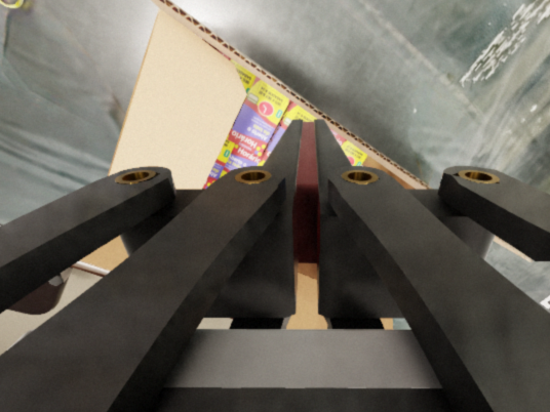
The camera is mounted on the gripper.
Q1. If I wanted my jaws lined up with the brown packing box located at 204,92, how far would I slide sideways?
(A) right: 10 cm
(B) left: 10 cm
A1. B

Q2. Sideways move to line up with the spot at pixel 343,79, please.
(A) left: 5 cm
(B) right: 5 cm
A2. B

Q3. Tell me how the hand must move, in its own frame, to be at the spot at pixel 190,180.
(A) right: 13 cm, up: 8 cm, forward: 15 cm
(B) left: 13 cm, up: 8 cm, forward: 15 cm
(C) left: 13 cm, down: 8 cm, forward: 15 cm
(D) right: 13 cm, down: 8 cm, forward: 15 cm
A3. C

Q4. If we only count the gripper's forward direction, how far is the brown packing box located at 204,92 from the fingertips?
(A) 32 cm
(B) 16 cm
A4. B

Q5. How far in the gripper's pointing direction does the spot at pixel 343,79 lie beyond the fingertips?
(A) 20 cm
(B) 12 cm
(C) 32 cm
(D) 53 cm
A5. C

